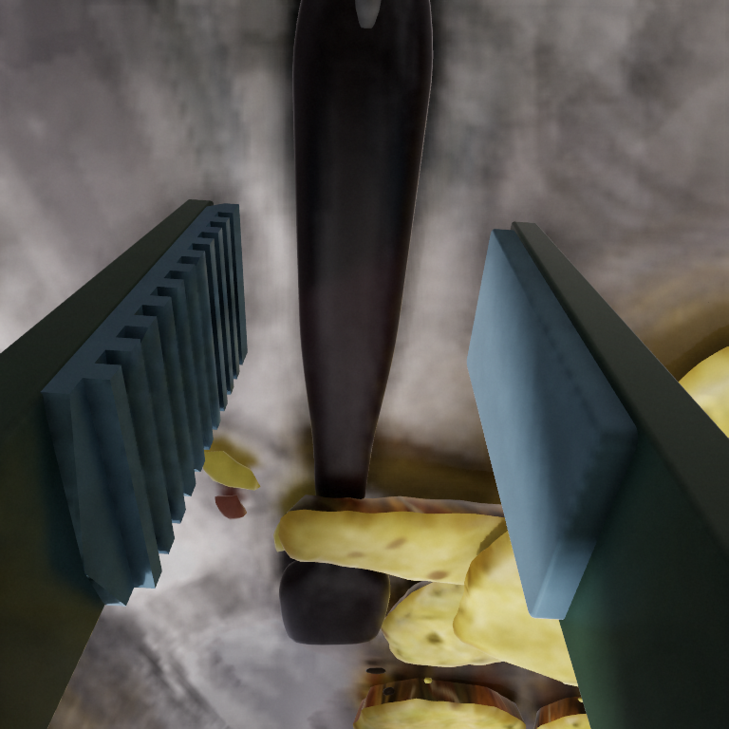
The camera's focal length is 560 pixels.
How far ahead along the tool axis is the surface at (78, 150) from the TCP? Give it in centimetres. 2 cm
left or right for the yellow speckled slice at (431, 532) right
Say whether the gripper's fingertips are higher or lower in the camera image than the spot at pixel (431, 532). higher
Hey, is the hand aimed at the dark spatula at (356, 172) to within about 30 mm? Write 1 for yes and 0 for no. 1
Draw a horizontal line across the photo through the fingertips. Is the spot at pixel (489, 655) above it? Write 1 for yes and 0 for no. 0
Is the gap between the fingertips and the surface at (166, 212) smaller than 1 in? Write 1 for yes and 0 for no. 0
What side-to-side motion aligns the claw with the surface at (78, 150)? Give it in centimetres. left: 5 cm
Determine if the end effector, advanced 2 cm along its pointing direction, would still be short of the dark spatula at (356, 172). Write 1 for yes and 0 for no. 0
